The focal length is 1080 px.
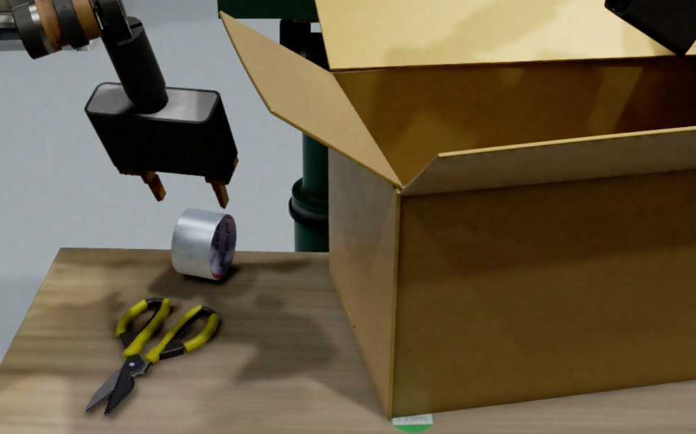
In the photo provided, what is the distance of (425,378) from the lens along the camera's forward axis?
106.3 cm

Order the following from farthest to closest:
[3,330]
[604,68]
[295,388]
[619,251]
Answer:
[3,330], [604,68], [295,388], [619,251]

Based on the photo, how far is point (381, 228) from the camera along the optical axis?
1.02m

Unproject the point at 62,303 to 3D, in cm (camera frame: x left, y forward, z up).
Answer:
(33.1, 126.0, -10.0)

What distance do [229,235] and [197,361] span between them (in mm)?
216

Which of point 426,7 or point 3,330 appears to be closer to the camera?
point 426,7

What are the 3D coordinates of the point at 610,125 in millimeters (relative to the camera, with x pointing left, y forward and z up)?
(-318, 1299, 111)

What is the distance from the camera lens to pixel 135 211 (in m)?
3.08

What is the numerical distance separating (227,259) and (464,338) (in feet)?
1.28

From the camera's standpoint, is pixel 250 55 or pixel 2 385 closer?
pixel 250 55

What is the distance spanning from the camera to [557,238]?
39.79 inches

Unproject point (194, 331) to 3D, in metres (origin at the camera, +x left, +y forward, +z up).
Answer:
(0.172, 1.212, -0.128)

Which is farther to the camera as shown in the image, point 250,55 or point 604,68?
point 604,68

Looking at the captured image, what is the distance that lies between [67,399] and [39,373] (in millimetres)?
59

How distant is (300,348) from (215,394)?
11.7 centimetres

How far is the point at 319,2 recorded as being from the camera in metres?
1.25

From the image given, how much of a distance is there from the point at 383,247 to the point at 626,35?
1.513 feet

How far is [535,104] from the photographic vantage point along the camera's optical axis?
126.3 centimetres

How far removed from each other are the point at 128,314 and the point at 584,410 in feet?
1.68

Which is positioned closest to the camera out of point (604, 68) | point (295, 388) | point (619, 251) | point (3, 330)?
point (619, 251)

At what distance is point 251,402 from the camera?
1102 mm

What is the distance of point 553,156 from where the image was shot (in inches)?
34.32

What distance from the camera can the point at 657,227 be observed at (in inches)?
40.47
